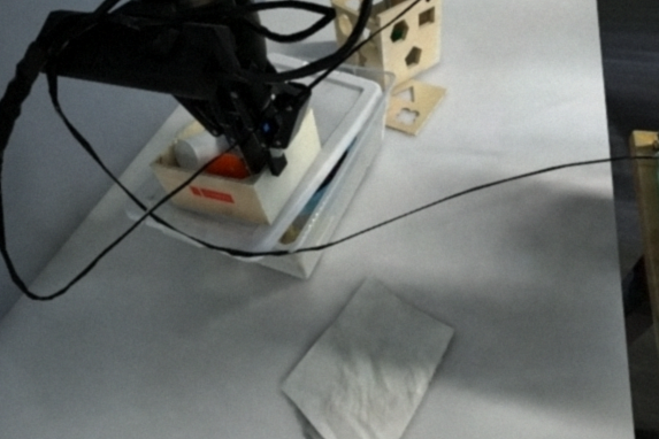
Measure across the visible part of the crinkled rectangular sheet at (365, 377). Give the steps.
Actual span ≈ 13.4 cm
Endpoints: (314, 345), (416, 409)
Span in pixels = √((416 - 314)² + (409 - 345)²) = 120 px
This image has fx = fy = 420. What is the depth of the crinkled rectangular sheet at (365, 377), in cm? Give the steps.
Distance = focal length × actual span / span in pixels = 420 × 13.4 / 120 = 46.9 cm
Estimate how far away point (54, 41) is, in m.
0.235
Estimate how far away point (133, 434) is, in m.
0.452
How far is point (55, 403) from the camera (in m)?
0.480
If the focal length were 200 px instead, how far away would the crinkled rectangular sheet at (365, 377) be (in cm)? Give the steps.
Distance = focal length × actual span / span in pixels = 200 × 13.4 / 120 = 22.3 cm
